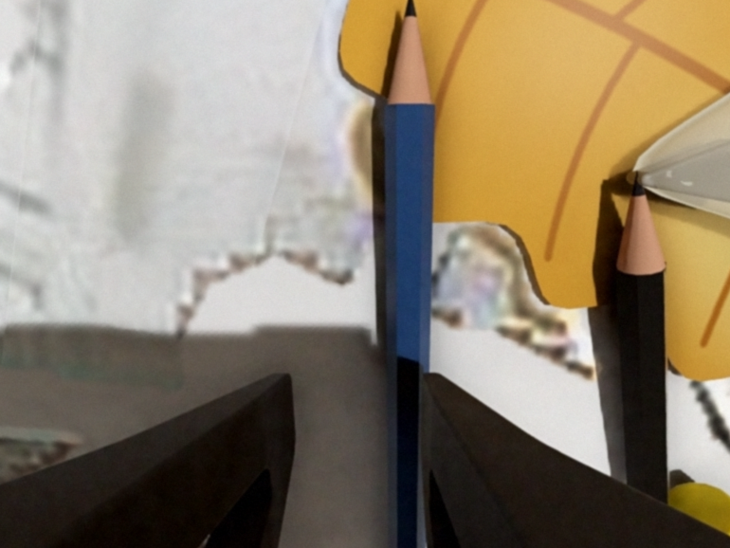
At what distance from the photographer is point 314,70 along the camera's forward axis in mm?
72

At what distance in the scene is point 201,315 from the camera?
87 millimetres

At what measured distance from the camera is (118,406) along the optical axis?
0.094m

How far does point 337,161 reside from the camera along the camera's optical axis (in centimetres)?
7.6

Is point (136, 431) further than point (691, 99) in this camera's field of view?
Yes

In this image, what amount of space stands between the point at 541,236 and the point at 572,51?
0.030m

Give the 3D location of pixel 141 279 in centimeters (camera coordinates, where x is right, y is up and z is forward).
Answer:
(-4.2, -0.1, 8.6)

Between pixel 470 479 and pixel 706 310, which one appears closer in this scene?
pixel 470 479

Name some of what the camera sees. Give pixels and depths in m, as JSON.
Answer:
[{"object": "blue pencil", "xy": [404, 475], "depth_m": 0.084}, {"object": "short black pencil", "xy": [649, 350], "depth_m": 0.071}]

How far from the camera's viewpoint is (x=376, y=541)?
10.0cm

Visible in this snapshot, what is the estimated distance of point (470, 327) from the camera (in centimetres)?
8.3

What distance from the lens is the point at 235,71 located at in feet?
0.240

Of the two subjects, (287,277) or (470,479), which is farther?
(287,277)

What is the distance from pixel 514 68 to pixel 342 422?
73 mm

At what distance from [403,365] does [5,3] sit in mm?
89

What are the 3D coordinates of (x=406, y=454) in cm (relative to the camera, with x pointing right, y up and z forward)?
(0.8, -3.3, 8.2)

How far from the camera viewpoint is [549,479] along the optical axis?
30mm

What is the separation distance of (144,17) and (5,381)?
0.077 m
